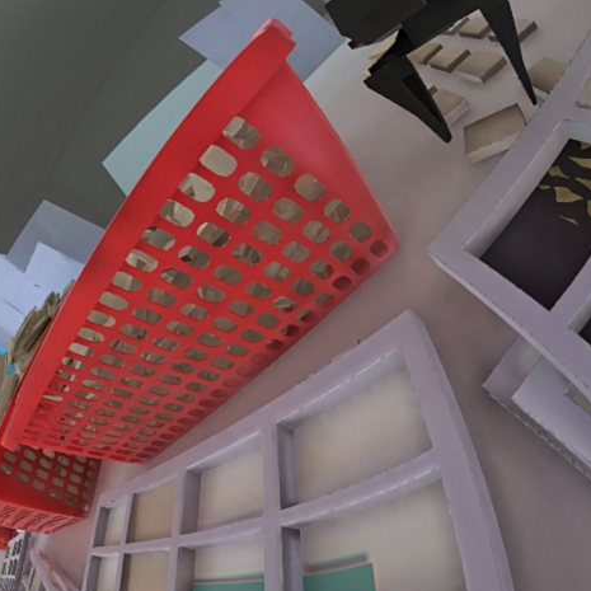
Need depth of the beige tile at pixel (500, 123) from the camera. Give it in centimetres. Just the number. 21.9
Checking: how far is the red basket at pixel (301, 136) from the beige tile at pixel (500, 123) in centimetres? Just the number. 16.3
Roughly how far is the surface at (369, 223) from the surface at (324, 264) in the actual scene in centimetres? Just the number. 5.3
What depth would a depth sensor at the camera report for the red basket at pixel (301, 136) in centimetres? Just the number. 17.7
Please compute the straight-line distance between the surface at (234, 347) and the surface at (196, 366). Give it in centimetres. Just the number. 4.2
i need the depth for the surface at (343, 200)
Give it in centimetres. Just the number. 21.3
